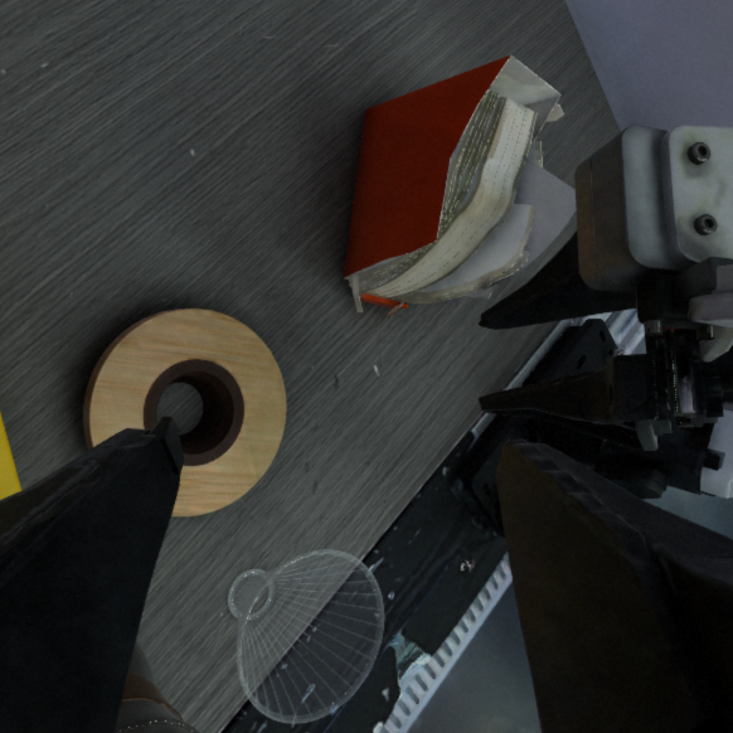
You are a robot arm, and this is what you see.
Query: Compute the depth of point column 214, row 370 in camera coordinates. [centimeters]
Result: 43.7 centimeters
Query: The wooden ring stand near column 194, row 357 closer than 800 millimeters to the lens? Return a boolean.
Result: True
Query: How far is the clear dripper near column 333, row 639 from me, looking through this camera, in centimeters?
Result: 46.0 centimeters
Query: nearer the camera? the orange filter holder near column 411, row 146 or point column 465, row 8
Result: The orange filter holder near column 411, row 146
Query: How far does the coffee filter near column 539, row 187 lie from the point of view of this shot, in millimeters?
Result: 445 millimeters
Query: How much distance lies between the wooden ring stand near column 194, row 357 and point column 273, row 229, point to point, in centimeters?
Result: 10.9 centimeters
